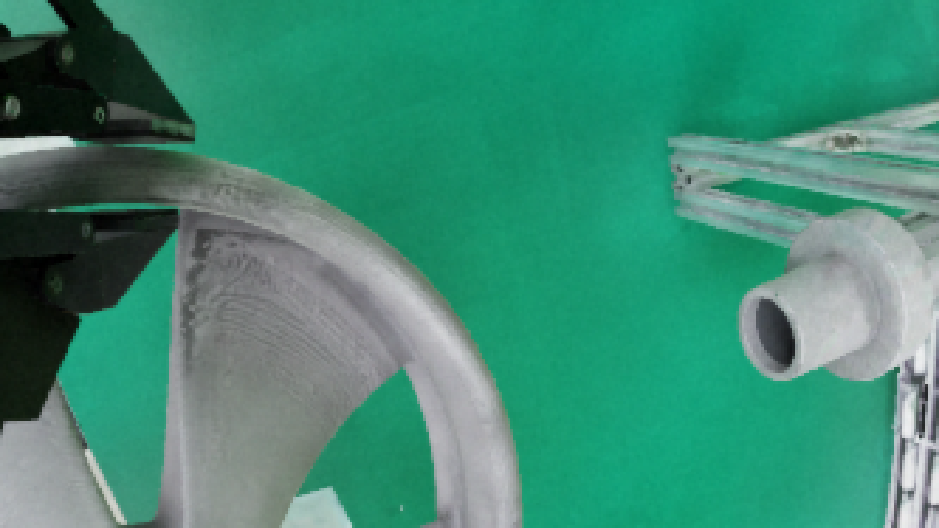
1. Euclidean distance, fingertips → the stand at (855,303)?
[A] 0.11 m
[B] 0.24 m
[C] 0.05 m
B
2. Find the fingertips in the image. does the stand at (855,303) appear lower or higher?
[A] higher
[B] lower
B
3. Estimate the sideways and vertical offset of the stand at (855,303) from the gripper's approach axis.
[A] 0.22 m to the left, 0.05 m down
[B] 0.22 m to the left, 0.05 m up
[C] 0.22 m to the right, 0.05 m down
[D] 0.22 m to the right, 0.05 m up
C
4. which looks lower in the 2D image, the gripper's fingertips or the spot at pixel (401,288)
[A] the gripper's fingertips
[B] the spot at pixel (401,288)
B
